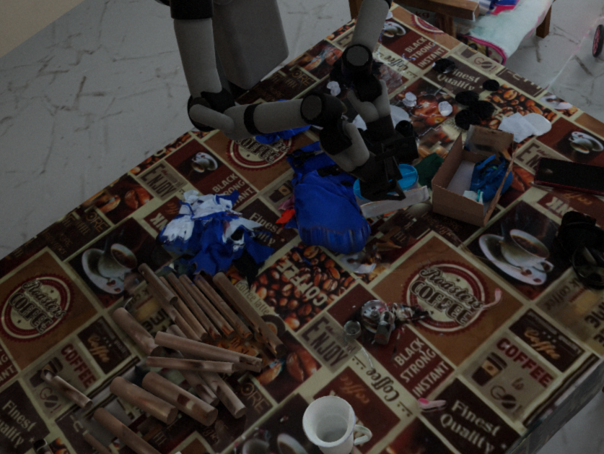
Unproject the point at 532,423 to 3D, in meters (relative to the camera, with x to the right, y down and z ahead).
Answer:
(0.412, 0.351, 1.371)

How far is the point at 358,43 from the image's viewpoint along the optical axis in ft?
5.244

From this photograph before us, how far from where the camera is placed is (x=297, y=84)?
200.0 centimetres

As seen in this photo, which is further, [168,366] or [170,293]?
[170,293]

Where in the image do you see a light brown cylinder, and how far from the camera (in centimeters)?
[168,340], 153.7 centimeters

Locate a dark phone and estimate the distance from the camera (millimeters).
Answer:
[600, 182], 1638 millimeters

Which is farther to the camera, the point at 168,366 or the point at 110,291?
the point at 110,291

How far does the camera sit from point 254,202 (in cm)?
178.7

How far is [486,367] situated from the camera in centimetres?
144.9

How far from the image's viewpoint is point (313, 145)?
6.087 ft

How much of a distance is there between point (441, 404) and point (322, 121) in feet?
1.869

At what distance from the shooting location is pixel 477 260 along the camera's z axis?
1.591 m

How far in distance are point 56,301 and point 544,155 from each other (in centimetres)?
114.4

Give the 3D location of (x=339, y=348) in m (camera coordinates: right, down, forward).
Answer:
(0.075, 0.241, 1.525)

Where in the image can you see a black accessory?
(581, 244)

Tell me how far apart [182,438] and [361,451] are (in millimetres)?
343

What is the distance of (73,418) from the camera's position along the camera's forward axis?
1.536 meters

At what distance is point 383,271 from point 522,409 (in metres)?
0.398

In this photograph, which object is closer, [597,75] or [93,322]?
[93,322]

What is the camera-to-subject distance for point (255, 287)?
164.7 cm
